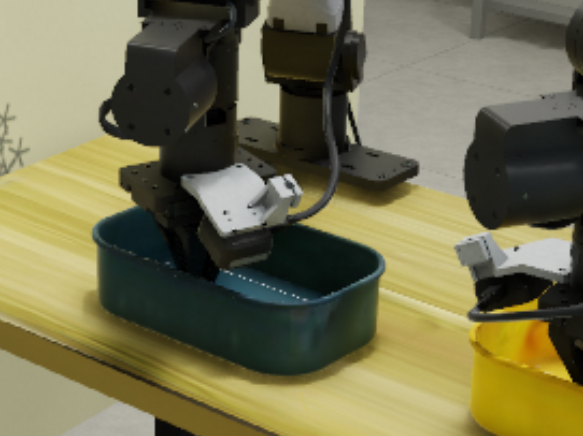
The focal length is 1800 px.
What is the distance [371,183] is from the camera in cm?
158.9

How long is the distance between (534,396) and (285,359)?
18.8 centimetres

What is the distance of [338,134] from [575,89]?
52.4 centimetres

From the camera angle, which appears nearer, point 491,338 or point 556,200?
point 556,200

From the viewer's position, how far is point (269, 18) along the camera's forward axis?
1.565 metres

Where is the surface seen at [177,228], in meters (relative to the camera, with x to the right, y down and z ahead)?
(-0.083, 0.008, 1.307)

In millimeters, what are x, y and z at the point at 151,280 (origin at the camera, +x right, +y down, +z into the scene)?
(-103, 46, 1317)

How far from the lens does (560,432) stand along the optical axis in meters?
1.170

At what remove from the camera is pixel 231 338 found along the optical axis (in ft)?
4.205

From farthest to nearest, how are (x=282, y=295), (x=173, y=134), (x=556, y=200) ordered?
(x=282, y=295), (x=173, y=134), (x=556, y=200)

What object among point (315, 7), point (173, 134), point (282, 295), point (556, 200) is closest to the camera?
point (556, 200)

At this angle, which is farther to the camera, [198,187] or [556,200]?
[198,187]

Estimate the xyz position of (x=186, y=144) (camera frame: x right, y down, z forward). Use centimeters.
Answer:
(-7.5, -5.2, 128.4)

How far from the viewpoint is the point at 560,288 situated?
1146mm

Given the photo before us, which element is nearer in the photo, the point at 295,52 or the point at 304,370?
the point at 304,370

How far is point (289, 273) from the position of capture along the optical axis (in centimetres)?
140.4

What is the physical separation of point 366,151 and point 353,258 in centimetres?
31.3

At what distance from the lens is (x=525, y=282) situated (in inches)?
46.42

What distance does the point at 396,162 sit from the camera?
1633mm

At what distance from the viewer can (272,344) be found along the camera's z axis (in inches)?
49.78

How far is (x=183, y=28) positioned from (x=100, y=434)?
1571mm

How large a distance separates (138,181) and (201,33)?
133 millimetres
